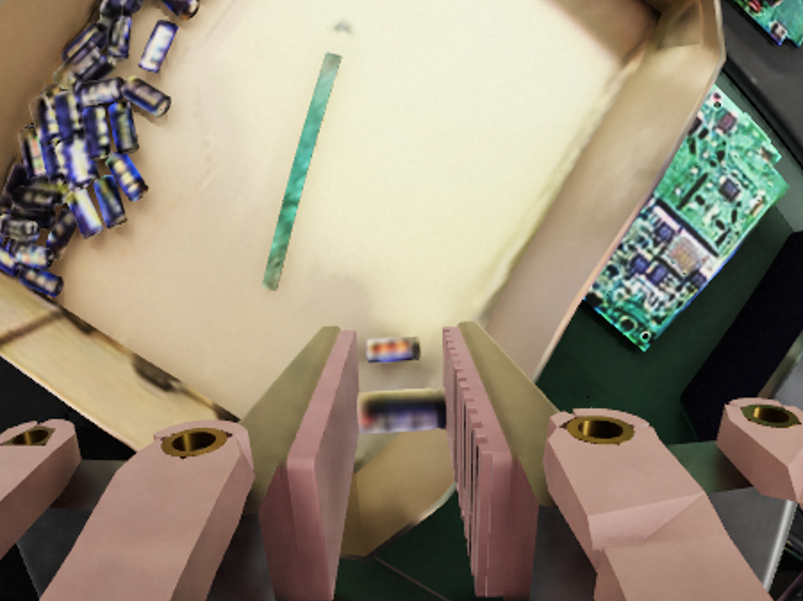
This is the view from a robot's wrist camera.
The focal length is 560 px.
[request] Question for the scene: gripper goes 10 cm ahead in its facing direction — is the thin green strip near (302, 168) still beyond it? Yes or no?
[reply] no
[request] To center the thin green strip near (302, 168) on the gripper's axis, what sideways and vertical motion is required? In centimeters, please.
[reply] 3 cm left / 5 cm up
